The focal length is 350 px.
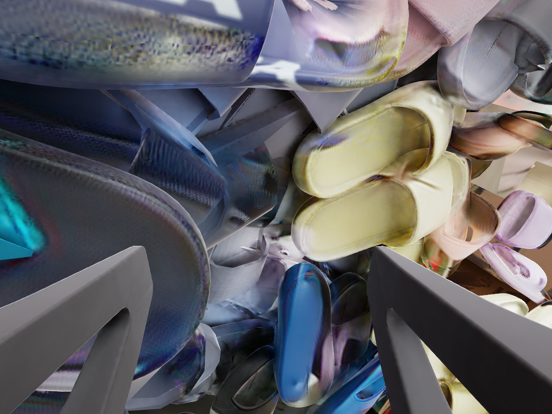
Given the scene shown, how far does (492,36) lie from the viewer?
367 millimetres

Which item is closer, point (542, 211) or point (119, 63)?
point (119, 63)

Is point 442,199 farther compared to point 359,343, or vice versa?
point 359,343

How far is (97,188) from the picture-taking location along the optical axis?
12.2 cm

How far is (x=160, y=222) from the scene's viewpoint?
13.1 cm

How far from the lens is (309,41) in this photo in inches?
7.36

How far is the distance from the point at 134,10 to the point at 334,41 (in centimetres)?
12.1

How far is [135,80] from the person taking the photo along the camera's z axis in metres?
0.12

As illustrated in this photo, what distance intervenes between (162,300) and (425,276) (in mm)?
112

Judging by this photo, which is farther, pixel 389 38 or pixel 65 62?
pixel 389 38

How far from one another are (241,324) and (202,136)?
31.9 cm

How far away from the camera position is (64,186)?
0.391 feet

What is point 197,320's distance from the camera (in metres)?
0.15

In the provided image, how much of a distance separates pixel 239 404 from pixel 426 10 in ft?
1.51

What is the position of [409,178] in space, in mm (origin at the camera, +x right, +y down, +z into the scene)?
(150, -32, 401)

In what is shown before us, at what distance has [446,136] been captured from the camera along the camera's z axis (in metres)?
0.40

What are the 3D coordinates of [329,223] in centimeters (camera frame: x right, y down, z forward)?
(6.3, 2.0, 42.0)
